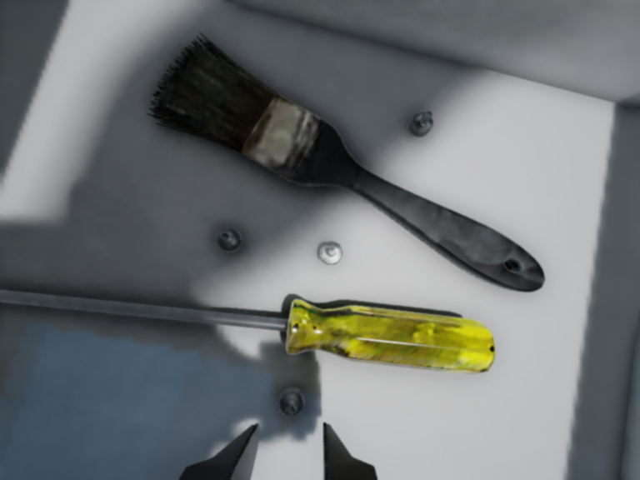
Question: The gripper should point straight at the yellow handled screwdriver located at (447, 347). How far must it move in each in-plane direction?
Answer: In the plane normal to the approach direction, the tool must move to align with the yellow handled screwdriver by 6.0 cm to the right and 2.8 cm up.

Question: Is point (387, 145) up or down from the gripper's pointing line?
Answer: In the end effector's frame, the vertical direction toward point (387, 145) is up.

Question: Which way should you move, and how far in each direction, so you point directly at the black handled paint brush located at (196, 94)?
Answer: Along its own axes, the gripper should go toward the black handled paint brush by 4.7 cm to the left and 13.8 cm up.

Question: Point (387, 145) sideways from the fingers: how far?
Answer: Measured sideways from the fingers, the position of point (387, 145) is 4.4 cm to the right.

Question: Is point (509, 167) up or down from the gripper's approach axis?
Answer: In gripper coordinates, pointing straight at point (509, 167) requires the gripper to move up.

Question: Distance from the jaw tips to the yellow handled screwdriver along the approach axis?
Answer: The approach-axis offset between the TCP and the yellow handled screwdriver is 0.8 cm.

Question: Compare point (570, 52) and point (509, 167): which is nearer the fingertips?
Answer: The fingertips lie closer to one of point (570, 52) and point (509, 167): point (509, 167).

